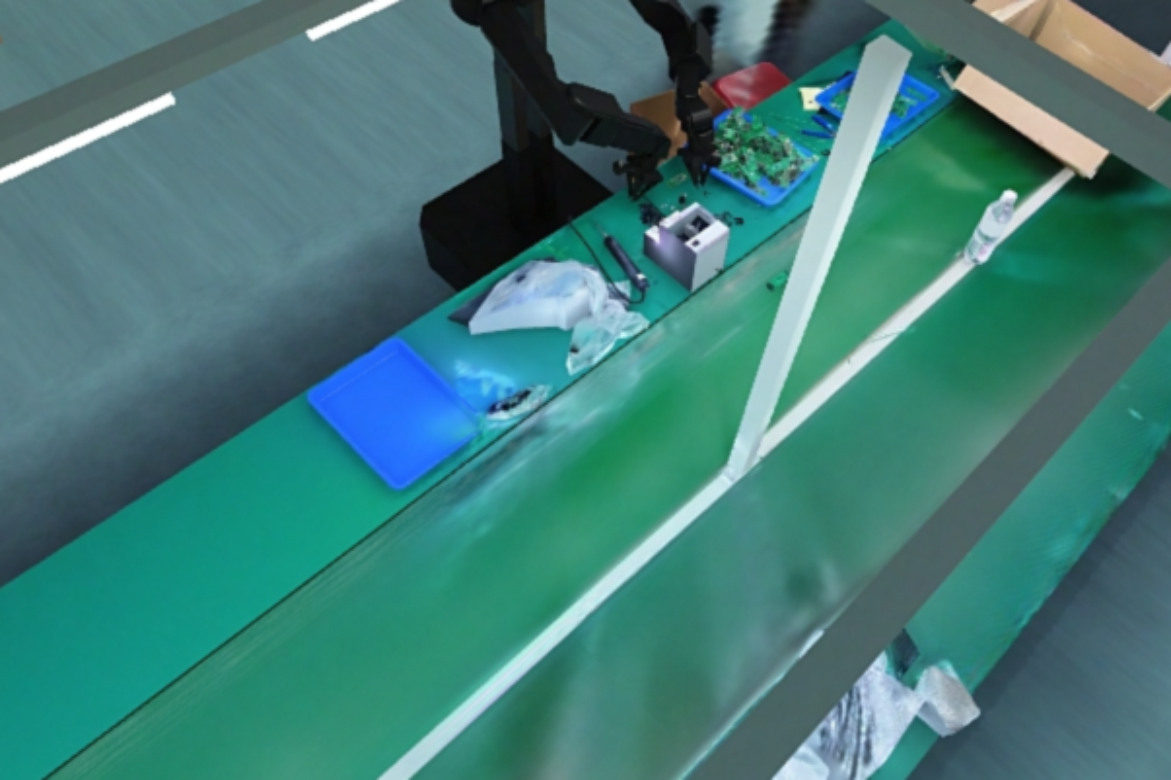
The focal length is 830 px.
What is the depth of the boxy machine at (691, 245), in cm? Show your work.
Physical size ≈ 19.5 cm
Edges: (661, 220), (719, 268)
Size in pixels = √((719 − 661)² + (268 − 220)²) = 75 px
Distance from the camera = focal length × physical size ÷ size in pixels = 830 × 19.5 ÷ 75 = 215.8 cm
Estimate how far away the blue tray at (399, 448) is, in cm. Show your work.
Physical size ≈ 25.8 cm
Edges: (356, 449), (435, 373)
Size in pixels = √((435 − 356)² + (449 − 373)²) = 110 px
Distance from the camera = focal length × physical size ÷ size in pixels = 830 × 25.8 ÷ 110 = 194.7 cm
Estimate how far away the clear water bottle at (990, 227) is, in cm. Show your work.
Physical size ≈ 19.1 cm
Edges: (971, 262), (1005, 203)
Size in pixels = √((1005 − 971)² + (262 − 203)²) = 68 px
Distance from the camera = focal length × physical size ÷ size in pixels = 830 × 19.1 ÷ 68 = 233.1 cm
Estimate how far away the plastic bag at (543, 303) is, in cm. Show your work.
Physical size ≈ 35.7 cm
Edges: (496, 284), (626, 338)
Size in pixels = √((626 − 496)² + (338 − 284)²) = 141 px
Distance from the camera = focal length × physical size ÷ size in pixels = 830 × 35.7 ÷ 141 = 210.1 cm
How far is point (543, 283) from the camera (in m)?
1.999
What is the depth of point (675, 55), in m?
2.248
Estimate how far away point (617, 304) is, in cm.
206.9
